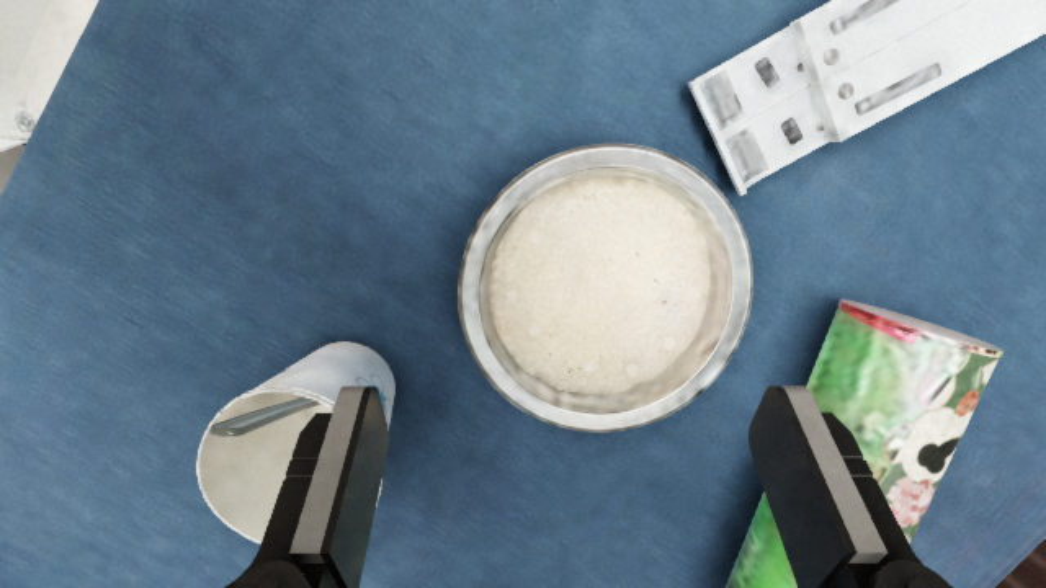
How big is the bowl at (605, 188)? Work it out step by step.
Actual span ≈ 13.6 cm
Opposite edges: (457, 288), (753, 288)
Span in the image = 753 - 457 = 296 px
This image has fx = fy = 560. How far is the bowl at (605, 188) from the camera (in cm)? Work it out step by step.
Distance = focal length * actual span / span in the image = 560 * 13.6 / 296 = 25.7 cm
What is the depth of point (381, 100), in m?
0.27
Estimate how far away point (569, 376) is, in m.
0.28
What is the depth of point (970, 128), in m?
0.28
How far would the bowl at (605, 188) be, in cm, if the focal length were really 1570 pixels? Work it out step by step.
Distance = focal length * actual span / span in the image = 1570 * 13.6 / 296 = 72.1 cm
